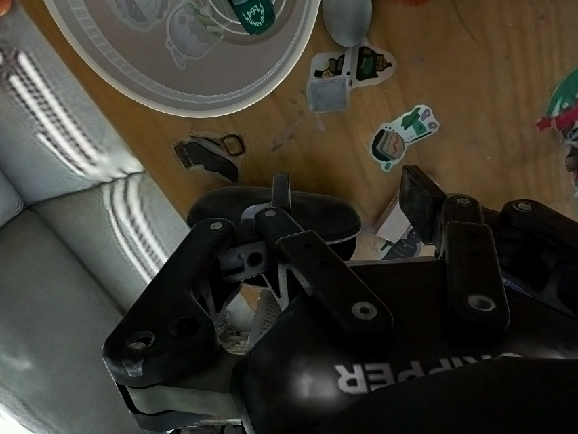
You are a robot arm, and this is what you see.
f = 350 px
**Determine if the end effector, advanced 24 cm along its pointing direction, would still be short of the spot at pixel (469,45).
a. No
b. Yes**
a. No

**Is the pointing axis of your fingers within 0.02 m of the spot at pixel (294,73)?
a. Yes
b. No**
b. No

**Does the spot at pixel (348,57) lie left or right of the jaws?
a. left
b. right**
b. right

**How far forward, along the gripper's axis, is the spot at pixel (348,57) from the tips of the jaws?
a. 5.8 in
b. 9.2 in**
a. 5.8 in

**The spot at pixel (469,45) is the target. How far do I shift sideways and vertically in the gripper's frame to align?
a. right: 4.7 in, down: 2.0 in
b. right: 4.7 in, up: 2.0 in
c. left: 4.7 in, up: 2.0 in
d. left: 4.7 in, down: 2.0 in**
b. right: 4.7 in, up: 2.0 in

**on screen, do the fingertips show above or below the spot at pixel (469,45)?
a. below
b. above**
a. below

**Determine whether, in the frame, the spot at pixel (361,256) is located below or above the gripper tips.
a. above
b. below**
b. below

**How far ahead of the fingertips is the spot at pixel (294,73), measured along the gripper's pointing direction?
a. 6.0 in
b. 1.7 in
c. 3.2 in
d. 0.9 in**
a. 6.0 in

